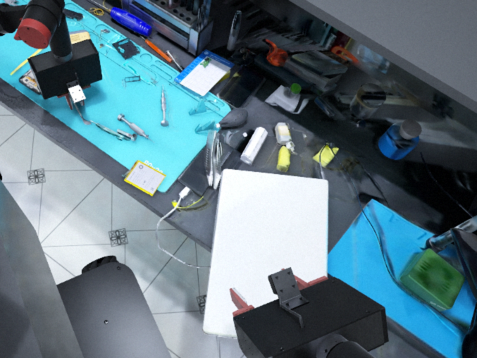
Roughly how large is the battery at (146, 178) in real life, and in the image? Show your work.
Physical span ≈ 7.9 cm
Edges: (130, 169), (159, 185)
Span in pixels = √((159 − 130)² + (185 − 169)²) = 33 px
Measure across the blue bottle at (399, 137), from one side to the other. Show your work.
Physical span ≈ 7.9 cm
Edges: (389, 127), (412, 149)
Span in pixels = √((412 − 389)² + (149 − 127)²) = 32 px
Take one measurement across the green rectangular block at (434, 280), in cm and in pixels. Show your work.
Physical span ≈ 9.7 cm
Edges: (422, 297), (449, 263)
Span in pixels = √((449 − 422)² + (297 − 263)²) = 43 px
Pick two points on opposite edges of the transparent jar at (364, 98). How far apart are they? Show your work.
Physical span ≈ 7.1 cm
Edges: (357, 91), (376, 109)
Span in pixels = √((376 − 357)² + (109 − 91)²) = 26 px
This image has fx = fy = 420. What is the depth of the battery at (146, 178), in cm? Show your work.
Depth = focal length × physical span / span in pixels = 420 × 7.9 / 33 = 100.5 cm
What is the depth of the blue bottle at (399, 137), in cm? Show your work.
Depth = focal length × physical span / span in pixels = 420 × 7.9 / 32 = 103.7 cm
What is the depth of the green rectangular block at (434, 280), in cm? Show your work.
Depth = focal length × physical span / span in pixels = 420 × 9.7 / 43 = 94.7 cm
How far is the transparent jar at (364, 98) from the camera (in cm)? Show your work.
Depth = focal length × physical span / span in pixels = 420 × 7.1 / 26 = 114.7 cm
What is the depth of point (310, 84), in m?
1.160
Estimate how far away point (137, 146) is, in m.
1.029
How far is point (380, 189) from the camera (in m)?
1.065
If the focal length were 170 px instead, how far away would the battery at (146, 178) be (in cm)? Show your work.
Depth = focal length × physical span / span in pixels = 170 × 7.9 / 33 = 40.7 cm
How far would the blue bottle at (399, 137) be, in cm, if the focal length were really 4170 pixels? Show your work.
Depth = focal length × physical span / span in pixels = 4170 × 7.9 / 32 = 1029.5 cm
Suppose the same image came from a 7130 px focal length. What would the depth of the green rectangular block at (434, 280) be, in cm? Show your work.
Depth = focal length × physical span / span in pixels = 7130 × 9.7 / 43 = 1608.4 cm
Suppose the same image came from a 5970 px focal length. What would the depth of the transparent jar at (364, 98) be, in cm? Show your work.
Depth = focal length × physical span / span in pixels = 5970 × 7.1 / 26 = 1630.3 cm
